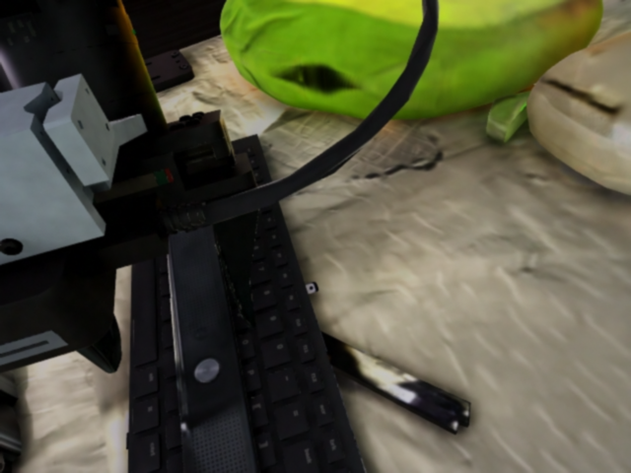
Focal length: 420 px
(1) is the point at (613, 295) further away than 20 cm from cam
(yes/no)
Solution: yes
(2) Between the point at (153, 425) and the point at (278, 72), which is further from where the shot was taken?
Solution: the point at (278, 72)
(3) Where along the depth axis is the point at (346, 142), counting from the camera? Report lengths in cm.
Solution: approximately 12.0 cm
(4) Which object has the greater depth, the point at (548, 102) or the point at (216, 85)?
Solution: the point at (216, 85)
